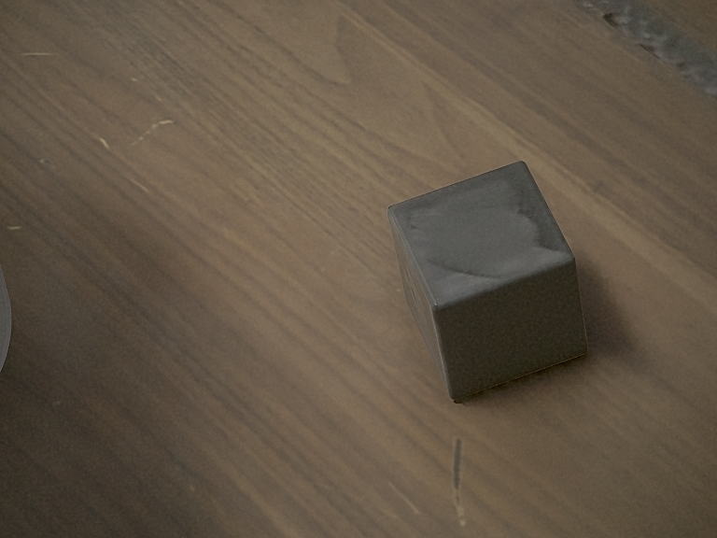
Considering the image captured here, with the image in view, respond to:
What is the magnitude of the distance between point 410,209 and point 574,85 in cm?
13.4

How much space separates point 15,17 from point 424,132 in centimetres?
19.6

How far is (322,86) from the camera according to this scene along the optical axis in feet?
3.772

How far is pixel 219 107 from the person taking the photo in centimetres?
115.1

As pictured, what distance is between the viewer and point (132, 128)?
1.151 meters

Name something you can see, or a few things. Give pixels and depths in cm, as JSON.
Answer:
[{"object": "dark gray block", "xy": [469, 272], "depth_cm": 100.0}]

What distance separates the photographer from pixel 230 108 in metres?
1.149

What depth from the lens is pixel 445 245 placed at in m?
1.010

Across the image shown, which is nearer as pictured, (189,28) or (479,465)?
(479,465)

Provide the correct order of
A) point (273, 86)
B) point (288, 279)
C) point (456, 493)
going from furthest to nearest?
point (273, 86), point (288, 279), point (456, 493)

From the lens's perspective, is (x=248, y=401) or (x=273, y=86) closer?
(x=248, y=401)

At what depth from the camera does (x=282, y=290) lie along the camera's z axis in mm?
1081

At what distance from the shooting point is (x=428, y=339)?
3.401 feet

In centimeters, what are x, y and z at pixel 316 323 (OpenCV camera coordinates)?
(-1.6, 2.0, 106.7)

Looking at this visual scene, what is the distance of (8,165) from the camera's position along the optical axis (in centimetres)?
114.7

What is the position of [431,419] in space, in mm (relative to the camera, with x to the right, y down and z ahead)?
(26, 54, 1029)

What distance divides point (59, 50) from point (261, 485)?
253 mm

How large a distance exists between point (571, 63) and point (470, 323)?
0.173 metres
